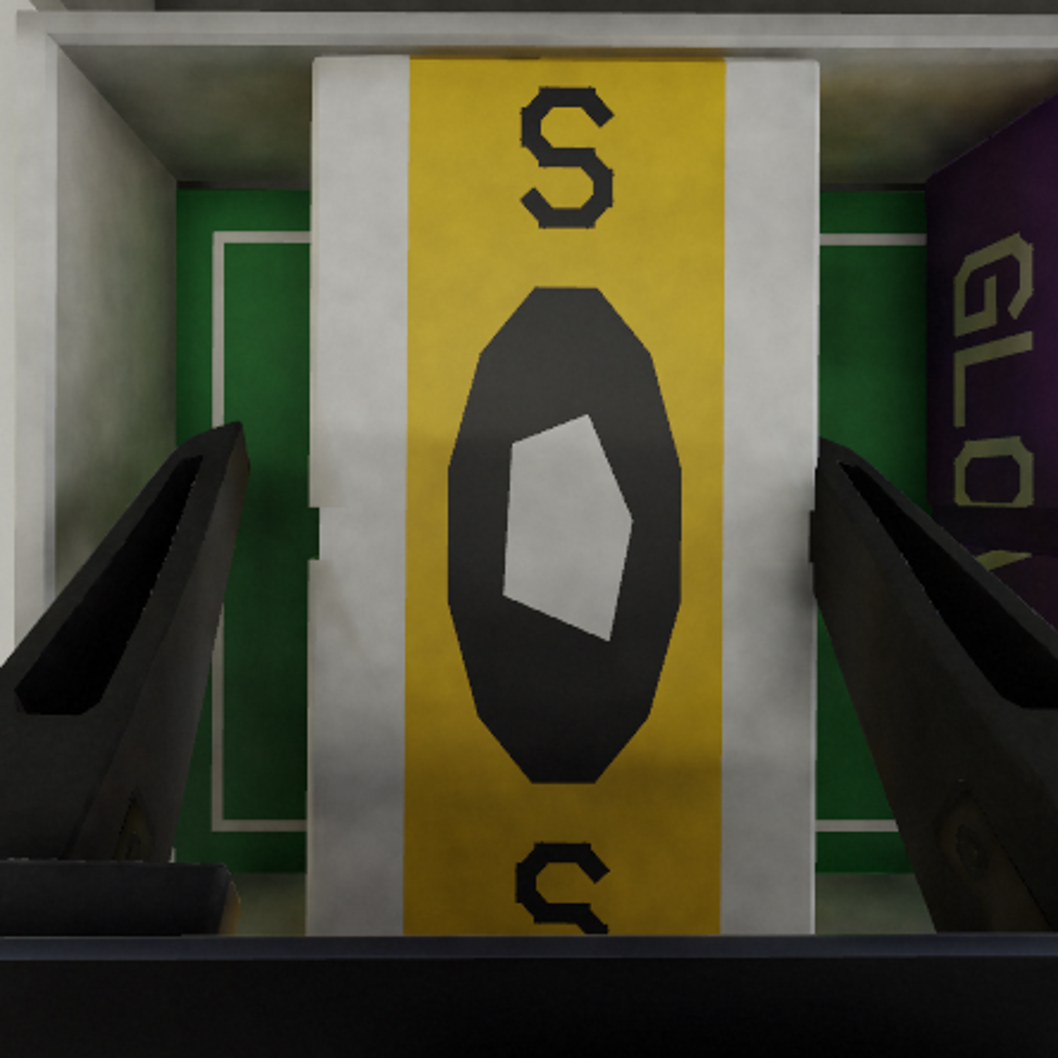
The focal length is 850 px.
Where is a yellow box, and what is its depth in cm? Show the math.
Pixel: (520, 396)
Edges: (309, 494), (814, 498)
Span in the image = sqrt((814 - 309)^2 + (498 - 494)^2) = 505 px
Real span: about 6.7 cm
Depth = focal length * real span / span in the image = 850 * 6.7 / 505 = 11.3 cm
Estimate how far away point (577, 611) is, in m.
0.113
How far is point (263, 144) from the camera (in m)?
0.144
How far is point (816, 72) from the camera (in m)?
0.114
